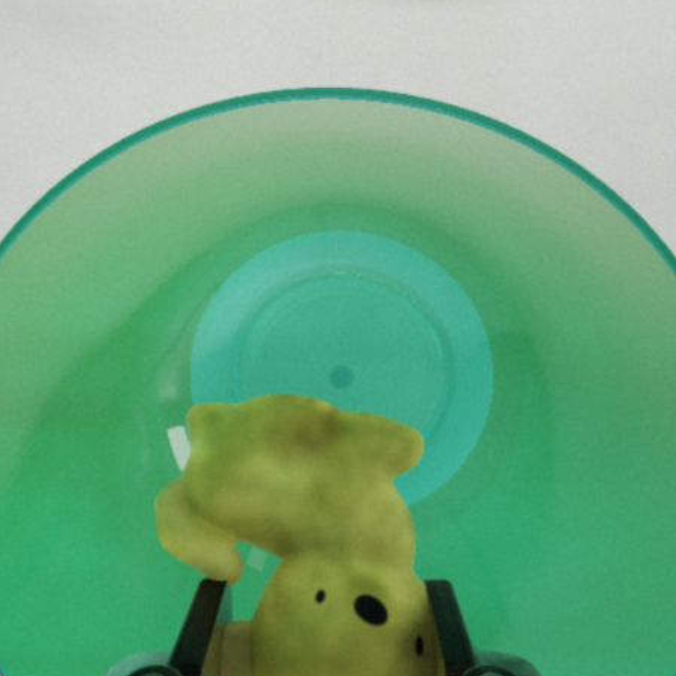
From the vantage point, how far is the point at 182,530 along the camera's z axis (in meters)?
0.169

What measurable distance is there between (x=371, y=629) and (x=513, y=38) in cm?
15.1

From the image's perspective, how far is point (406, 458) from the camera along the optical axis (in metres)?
0.183

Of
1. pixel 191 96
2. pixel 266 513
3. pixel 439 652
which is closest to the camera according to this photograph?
pixel 439 652

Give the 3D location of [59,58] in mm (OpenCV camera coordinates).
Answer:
(-76, -76, 191)

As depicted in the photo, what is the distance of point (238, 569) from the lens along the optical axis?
16.8 cm

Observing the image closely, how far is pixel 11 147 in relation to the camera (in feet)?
0.648

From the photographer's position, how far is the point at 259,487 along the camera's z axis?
0.559 ft

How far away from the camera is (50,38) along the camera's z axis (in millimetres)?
190

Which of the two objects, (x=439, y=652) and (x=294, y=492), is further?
(x=294, y=492)

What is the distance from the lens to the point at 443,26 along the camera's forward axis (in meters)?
0.186

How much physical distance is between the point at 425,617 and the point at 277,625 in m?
0.033

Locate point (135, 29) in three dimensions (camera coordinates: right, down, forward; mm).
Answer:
(-55, -83, 189)

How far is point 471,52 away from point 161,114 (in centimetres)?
8.6

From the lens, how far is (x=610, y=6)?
0.184 m

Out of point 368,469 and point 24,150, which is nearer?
point 368,469

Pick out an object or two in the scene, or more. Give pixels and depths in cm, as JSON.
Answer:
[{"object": "yellow toy", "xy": [322, 652], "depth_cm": 14.8}]

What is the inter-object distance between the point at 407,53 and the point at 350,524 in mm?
123
